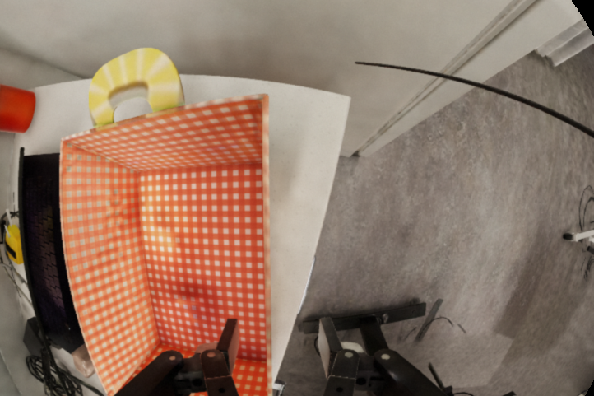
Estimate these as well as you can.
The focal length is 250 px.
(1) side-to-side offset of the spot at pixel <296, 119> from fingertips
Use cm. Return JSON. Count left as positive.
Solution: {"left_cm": -1.6}
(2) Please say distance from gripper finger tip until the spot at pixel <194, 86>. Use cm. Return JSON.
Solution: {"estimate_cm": 23.6}
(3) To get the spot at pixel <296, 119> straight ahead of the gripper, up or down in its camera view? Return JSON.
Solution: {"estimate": "up"}
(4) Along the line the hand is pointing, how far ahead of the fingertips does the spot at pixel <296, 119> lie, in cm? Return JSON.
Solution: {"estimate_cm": 7.4}
